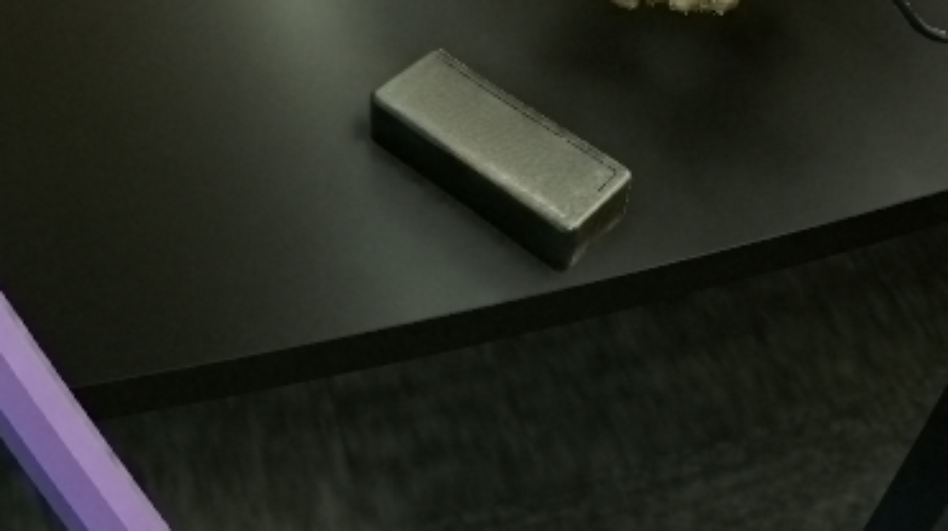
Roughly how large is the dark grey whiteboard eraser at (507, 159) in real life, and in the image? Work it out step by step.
Physical span ≈ 12.9 cm
Endpoints: (391, 77), (607, 231)
Span in the image = sqrt((607 - 391)^2 + (231 - 77)^2) = 265 px
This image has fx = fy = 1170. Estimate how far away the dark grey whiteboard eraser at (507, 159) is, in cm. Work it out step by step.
Depth = focal length * physical span / span in the image = 1170 * 12.9 / 265 = 57.0 cm
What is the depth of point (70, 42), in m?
0.66
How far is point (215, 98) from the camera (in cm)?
61.4
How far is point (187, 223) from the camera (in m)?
0.55
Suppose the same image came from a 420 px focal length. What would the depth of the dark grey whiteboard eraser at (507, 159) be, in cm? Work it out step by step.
Depth = focal length * physical span / span in the image = 420 * 12.9 / 265 = 20.4 cm
